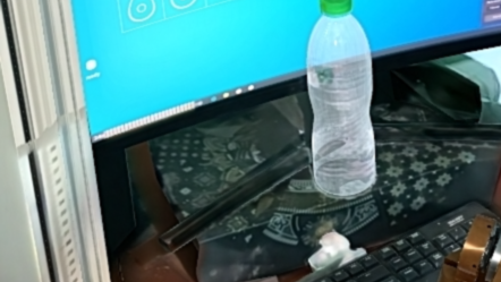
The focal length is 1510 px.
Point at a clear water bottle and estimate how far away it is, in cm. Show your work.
Pixel: (349, 163)
Edges: (311, 106), (370, 103)
Span in pixels = √((370 − 311)² + (106 − 103)²) = 59 px
Physical span ≈ 6.0 cm
Distance = focal length × physical span / span in pixels = 1510 × 6.0 / 59 = 153.6 cm
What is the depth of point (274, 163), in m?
1.61
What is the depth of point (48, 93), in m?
1.04
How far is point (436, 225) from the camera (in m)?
1.65
